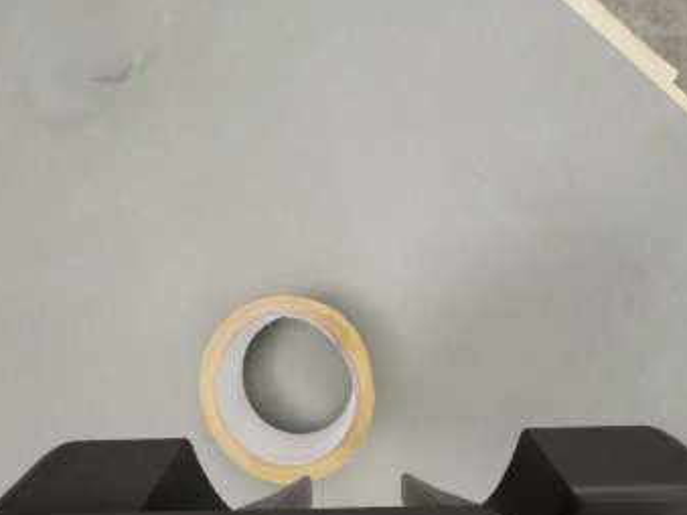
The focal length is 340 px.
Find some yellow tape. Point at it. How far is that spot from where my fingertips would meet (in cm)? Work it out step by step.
Where the fingertips would meet: pixel (356, 484), depth ≈ 14.3 cm
Yellow tape: pixel (300, 457), depth ≈ 18.1 cm
Forward = object depth − fingertip depth = 18.1 − 14.3 = 3.8 cm
Right of the fingertips ≈ -2.8 cm
Down from the fingertips ≈ 0.8 cm
Straight-line distance = √(forward² + right² + down²) = √(3.8² + (-2.8)² + 0.8²) = 4.8 cm
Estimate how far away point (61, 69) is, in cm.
23.6
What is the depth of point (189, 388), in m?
0.22
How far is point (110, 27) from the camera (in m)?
0.24
